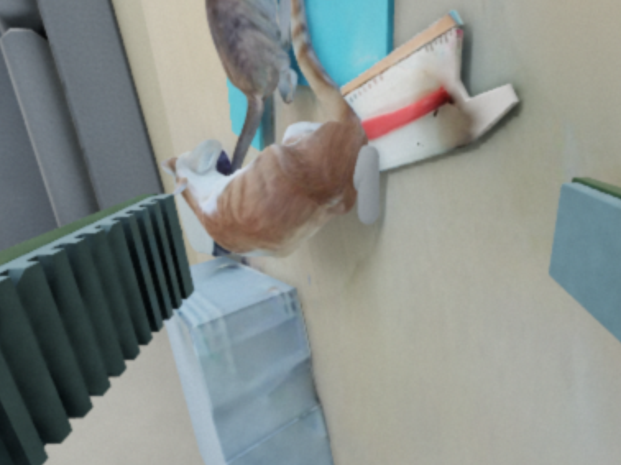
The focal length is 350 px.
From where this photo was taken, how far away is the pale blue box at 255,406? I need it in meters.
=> 0.734 meters
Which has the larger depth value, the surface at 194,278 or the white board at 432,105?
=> the surface at 194,278
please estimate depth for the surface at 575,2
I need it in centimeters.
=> 19.7 centimeters
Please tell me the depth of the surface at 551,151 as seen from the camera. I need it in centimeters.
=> 23.3 centimeters
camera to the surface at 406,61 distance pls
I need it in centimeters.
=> 31.3 centimeters
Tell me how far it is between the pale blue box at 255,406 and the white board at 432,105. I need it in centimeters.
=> 66.1 centimeters
